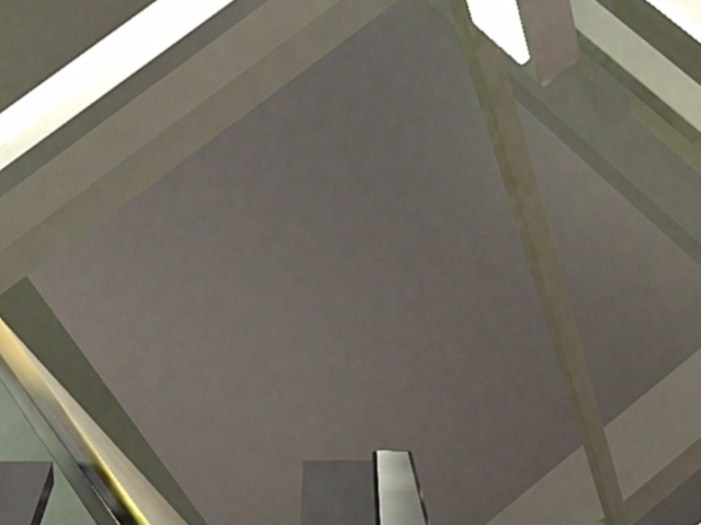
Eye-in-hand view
**Need the farther of the surface at (677, 127) and the surface at (494, 83) from the camera.**
the surface at (494, 83)

**When you look at this photo, can you tell me which of the two, the surface at (500, 147) or the surface at (554, 36), is positioned farther away from the camera that took it?**
the surface at (500, 147)

**Work out how far the surface at (565, 358) is from the camera's viewpoint.**
196.2 centimeters

**So how far away from us is the surface at (311, 487) in this picture?**
16.8 centimeters

**Give me the range from the camera to the surface at (601, 34).**
109.3 centimeters

**What is the direct line distance between the surface at (554, 36) and the surface at (311, 487)?**
94.9 centimeters

